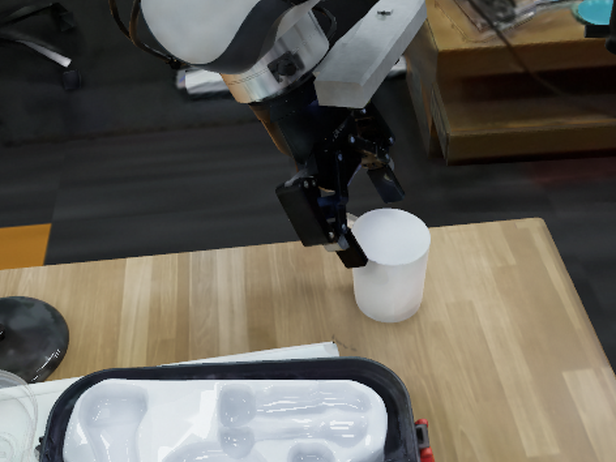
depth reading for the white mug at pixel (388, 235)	29 inches
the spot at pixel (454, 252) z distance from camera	32 inches
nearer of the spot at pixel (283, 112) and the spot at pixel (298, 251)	the spot at pixel (283, 112)
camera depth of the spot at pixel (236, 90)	25 inches
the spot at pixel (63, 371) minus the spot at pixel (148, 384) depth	8 inches
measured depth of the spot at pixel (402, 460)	19 inches
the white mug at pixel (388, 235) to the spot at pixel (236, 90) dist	8 inches
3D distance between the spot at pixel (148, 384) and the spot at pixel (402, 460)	7 inches
